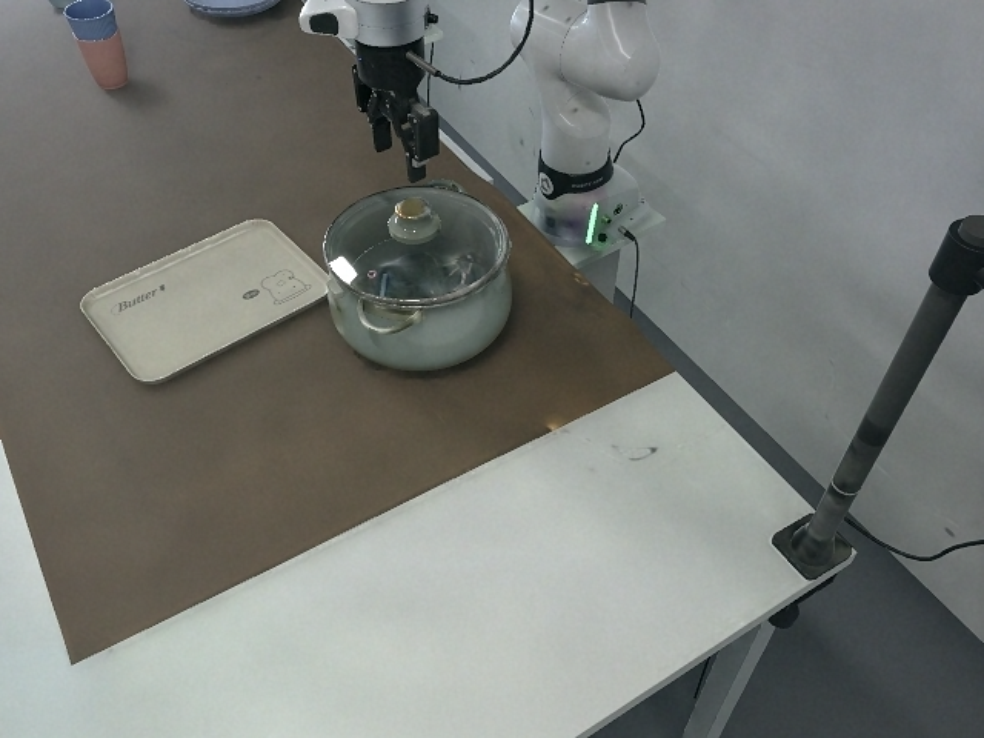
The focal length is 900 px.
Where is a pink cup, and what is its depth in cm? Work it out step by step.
Position in the image: (114, 74)
Opposite edges: (86, 64), (124, 56)
Apparent size = √((124 − 86)² + (64 − 56)²) = 39 px
Physical size ≈ 6.8 cm
Distance from the camera = focal length × physical size / apparent size = 900 × 6.8 / 39 = 156.9 cm
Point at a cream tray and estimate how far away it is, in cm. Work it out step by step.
Position in the image: (225, 288)
Opposite edges: (108, 345), (301, 249)
Apparent size = √((301 − 108)² + (345 − 249)²) = 216 px
Physical size ≈ 30.6 cm
Distance from the camera = focal length × physical size / apparent size = 900 × 30.6 / 216 = 127.5 cm
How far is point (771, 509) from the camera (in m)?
1.070
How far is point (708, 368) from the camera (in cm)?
220.6
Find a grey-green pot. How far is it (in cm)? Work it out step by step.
Position in the image: (391, 340)
Opposite edges: (339, 333), (511, 284)
Apparent size = √((511 − 339)² + (333 − 284)²) = 179 px
Physical size ≈ 23.4 cm
Distance from the camera = focal length × physical size / apparent size = 900 × 23.4 / 179 = 117.7 cm
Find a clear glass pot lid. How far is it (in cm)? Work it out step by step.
Position in the image: (435, 239)
Opposite edges: (322, 245), (505, 245)
Apparent size = 505 − 322 = 183 px
Physical size ≈ 23.5 cm
Distance from the camera = focal length × physical size / apparent size = 900 × 23.5 / 183 = 115.6 cm
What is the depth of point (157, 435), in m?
1.128
